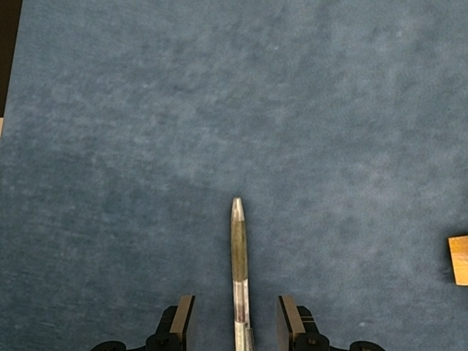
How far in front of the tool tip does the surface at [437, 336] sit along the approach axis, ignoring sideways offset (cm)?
About 8.2 cm

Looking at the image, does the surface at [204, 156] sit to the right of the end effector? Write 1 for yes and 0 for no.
0

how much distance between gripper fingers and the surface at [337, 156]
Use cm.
About 12.6 cm

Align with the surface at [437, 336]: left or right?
Right

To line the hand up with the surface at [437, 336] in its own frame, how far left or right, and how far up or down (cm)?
Right by 13.8 cm / down by 5.5 cm

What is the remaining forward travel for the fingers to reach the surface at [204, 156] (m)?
About 0.083 m

